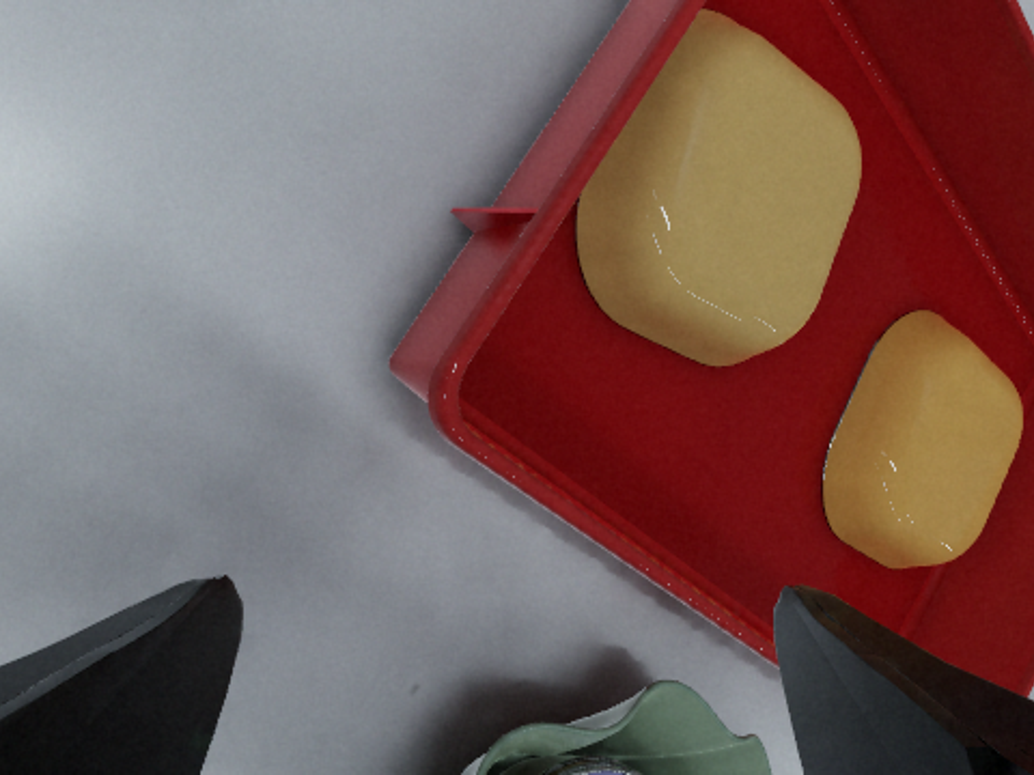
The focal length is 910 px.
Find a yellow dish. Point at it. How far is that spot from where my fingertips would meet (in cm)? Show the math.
Where the fingertips would meet: pixel (497, 579), depth ~ 13.2 cm
Yellow dish: pixel (933, 478), depth ~ 49.2 cm
Ahead = object depth - fingertip depth = 49.2 - 13.2 = 36.0 cm
Right of the fingertips ~ 21.5 cm
Down from the fingertips ~ 2.2 cm
Straight-line distance = sqrt(ahead**2 + right**2 + down**2) = sqrt(36.0**2 + 21.5**2 + 2.2**2) = 42.0 cm
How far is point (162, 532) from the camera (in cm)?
30.5
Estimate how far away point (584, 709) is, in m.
0.432
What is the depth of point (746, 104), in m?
0.363
